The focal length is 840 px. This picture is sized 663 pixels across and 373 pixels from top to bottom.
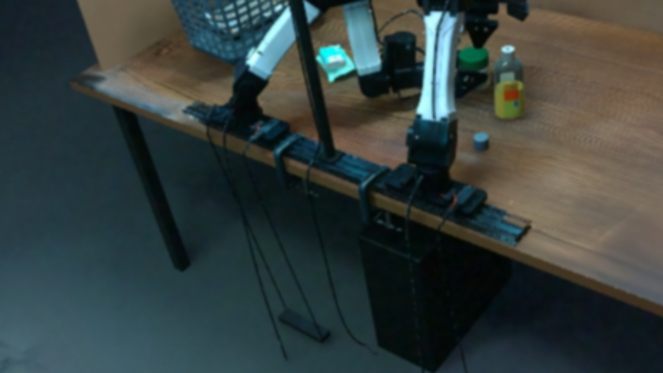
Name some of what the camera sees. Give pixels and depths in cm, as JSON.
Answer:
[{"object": "bottle", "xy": [515, 86], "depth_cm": 174.7}]

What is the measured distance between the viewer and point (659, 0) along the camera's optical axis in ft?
6.309

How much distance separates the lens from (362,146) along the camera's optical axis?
180.7 centimetres

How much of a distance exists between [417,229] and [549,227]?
0.561m

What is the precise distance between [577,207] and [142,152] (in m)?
1.324

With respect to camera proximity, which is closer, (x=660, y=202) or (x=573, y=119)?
(x=660, y=202)

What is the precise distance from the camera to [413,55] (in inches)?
71.36

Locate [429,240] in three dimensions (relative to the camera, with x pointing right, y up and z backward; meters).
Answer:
(0.236, -0.131, -2.011)

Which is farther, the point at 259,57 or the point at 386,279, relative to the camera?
the point at 386,279

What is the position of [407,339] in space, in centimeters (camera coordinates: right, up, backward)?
(20.1, -40.2, -219.9)

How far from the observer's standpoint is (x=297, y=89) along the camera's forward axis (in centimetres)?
203.1

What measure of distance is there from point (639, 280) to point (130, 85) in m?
1.367

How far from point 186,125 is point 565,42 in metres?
0.929

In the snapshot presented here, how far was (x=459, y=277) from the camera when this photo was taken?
2.160 metres

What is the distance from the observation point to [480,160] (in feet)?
5.589

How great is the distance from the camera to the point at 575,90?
1.842 m

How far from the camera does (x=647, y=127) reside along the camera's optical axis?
5.577 ft

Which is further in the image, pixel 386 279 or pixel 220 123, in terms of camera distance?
pixel 386 279
